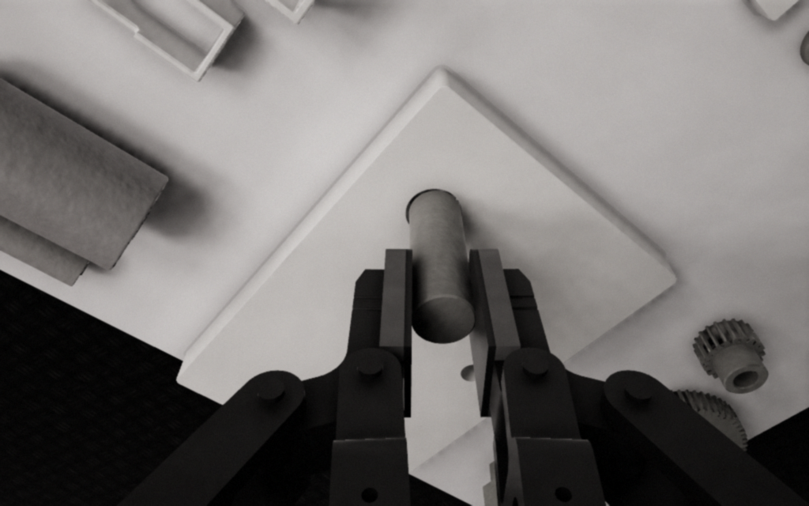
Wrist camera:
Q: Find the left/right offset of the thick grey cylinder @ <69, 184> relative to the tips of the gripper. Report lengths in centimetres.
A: Left 9.8 centimetres.
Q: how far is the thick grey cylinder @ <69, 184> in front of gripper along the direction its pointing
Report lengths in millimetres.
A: Approx. 23 millimetres.
